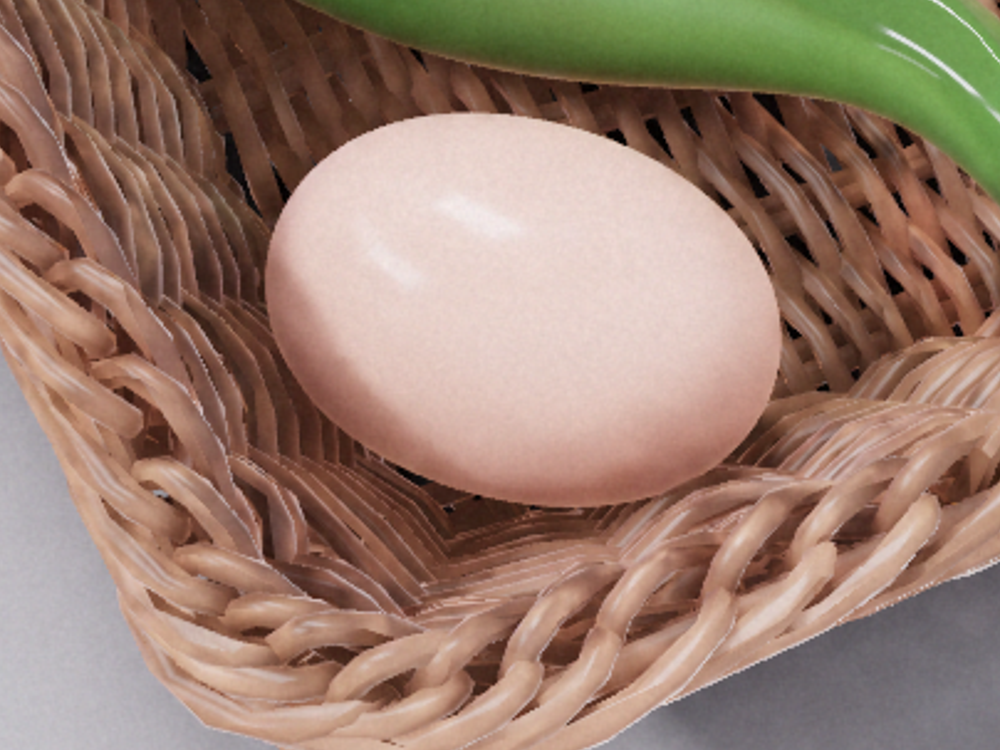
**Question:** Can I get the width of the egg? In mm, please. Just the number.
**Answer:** 56

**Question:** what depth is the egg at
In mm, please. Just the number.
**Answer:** 197

